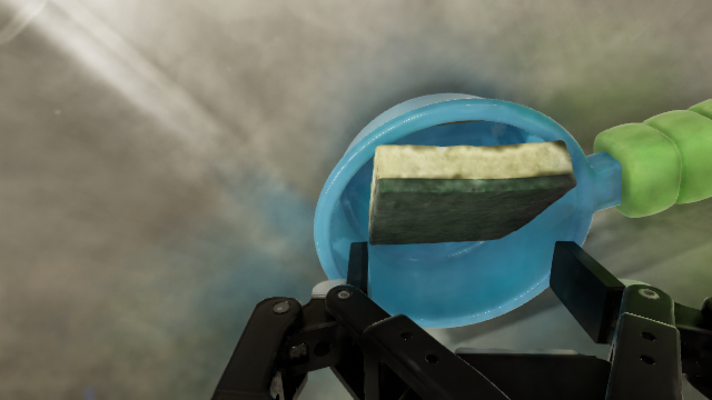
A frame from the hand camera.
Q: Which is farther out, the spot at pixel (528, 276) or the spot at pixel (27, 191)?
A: That's the spot at pixel (528, 276).
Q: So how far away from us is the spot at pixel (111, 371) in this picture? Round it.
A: It's roughly 4 inches from the lens.
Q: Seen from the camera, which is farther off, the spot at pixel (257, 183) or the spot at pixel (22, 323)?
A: Farther: the spot at pixel (257, 183)
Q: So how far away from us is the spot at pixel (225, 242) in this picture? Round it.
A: Approximately 7 inches.
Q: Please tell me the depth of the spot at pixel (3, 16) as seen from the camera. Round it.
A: The spot at pixel (3, 16) sits about 6 inches away.
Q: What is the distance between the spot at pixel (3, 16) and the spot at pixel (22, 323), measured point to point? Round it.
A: The distance is about 4 inches.
